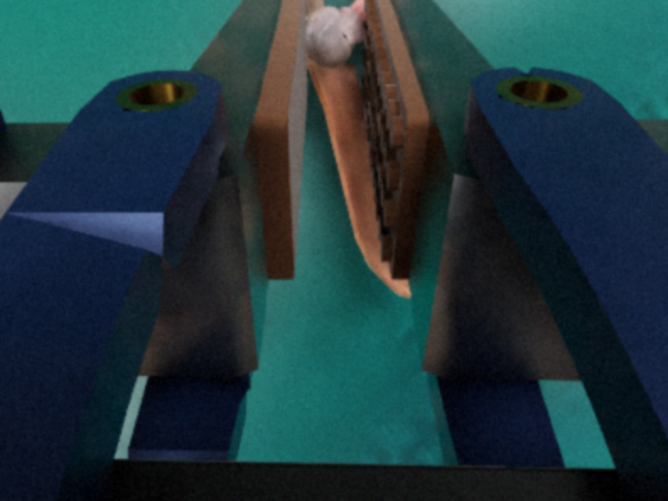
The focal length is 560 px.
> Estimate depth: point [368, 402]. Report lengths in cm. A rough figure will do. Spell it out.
twelve centimetres
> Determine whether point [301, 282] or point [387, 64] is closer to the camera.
point [387, 64]
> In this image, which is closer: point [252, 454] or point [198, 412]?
point [198, 412]
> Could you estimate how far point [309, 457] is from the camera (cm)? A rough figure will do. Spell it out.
twelve centimetres
